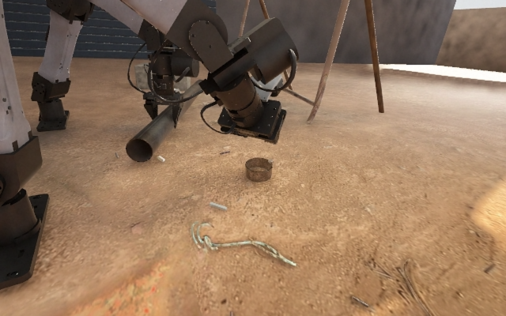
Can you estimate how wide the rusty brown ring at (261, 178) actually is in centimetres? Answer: 5.7 cm
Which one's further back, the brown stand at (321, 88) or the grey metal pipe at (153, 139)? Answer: the brown stand
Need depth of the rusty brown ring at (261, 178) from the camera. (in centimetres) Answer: 54.2 cm
